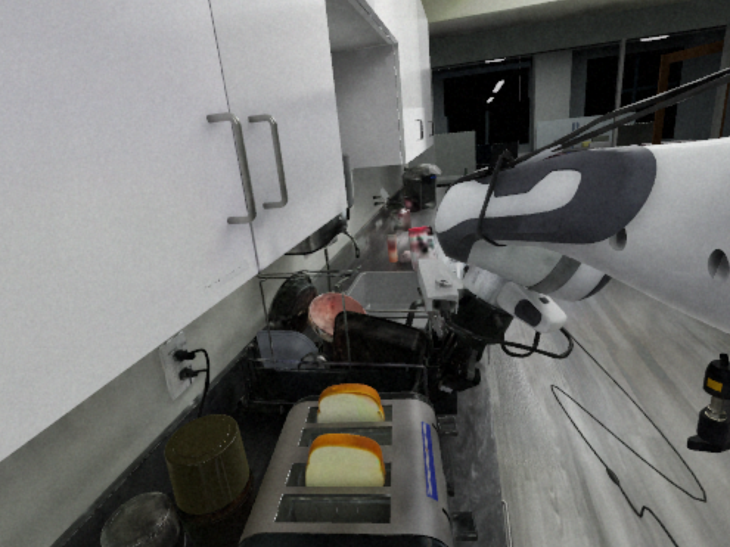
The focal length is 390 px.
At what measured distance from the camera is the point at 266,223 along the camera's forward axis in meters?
0.48

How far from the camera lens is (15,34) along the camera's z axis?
0.21 meters

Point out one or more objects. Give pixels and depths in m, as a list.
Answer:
- bread slice (342, 459): 0.497 m
- black dish rack (288, 388): 0.850 m

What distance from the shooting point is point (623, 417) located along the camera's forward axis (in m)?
2.02

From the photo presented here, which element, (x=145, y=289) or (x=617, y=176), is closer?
(x=617, y=176)

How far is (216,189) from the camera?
38.5 centimetres

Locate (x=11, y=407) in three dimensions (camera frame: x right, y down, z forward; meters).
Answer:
(-0.192, 0.071, 0.213)

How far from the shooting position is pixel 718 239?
0.17 meters

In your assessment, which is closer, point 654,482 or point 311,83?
point 311,83

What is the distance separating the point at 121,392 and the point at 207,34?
581mm

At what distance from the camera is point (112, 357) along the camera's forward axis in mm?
274

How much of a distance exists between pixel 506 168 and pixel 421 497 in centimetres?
38.4

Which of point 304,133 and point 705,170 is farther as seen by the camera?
point 304,133

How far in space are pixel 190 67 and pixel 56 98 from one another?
0.477ft

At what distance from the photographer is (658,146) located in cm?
21.2

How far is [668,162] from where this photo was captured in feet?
0.66

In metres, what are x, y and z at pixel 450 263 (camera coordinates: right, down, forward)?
(0.385, -0.057, 1.801)

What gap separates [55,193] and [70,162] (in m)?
0.02
